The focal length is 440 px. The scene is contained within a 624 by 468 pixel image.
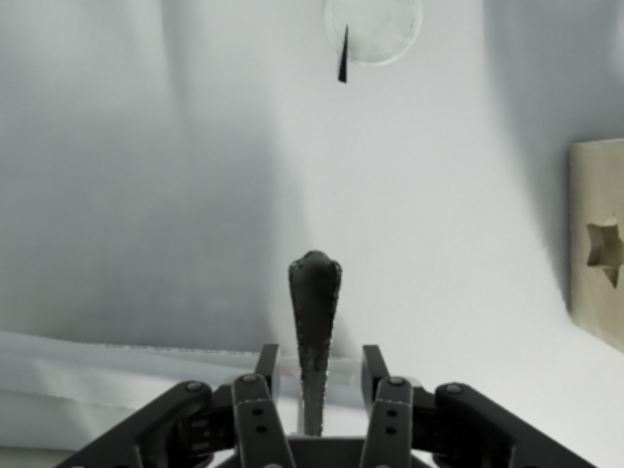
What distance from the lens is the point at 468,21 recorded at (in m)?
0.315

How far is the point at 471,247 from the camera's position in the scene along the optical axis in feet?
1.114

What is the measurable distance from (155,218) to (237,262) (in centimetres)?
7.0

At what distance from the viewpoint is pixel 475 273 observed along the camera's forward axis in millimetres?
342

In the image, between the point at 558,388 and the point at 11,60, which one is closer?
the point at 11,60

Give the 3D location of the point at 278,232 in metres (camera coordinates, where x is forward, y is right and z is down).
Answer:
(0.338, -0.026, -0.001)

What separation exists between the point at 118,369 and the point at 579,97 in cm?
35.3

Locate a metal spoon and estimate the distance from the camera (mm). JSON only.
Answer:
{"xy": [313, 287], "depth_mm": 213}

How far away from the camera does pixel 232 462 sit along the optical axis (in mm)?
114

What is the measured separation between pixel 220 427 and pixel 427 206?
0.778ft

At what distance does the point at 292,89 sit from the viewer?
32.2 centimetres

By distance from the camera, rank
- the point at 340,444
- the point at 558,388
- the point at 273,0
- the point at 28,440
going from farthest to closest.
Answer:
1. the point at 558,388
2. the point at 273,0
3. the point at 28,440
4. the point at 340,444

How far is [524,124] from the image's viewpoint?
1.067 feet

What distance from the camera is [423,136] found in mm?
327

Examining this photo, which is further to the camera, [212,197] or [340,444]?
[212,197]

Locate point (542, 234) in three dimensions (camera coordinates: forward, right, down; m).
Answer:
(0.338, 0.177, 0.001)

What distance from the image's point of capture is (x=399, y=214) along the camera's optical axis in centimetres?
33.6

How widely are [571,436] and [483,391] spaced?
8.6 cm
